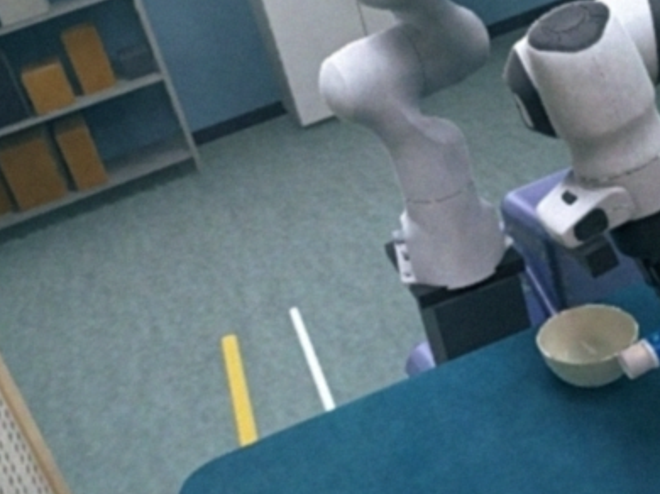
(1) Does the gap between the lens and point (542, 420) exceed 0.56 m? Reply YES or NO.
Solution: YES
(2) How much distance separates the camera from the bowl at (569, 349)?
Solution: Looks like 1.120 m.
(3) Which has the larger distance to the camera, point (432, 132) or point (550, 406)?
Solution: Point (432, 132), it's more distant.
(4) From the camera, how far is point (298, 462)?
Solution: I'd estimate 1.109 m.
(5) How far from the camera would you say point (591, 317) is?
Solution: Looks like 1.116 m.
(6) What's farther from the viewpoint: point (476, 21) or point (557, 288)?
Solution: Probably point (557, 288).
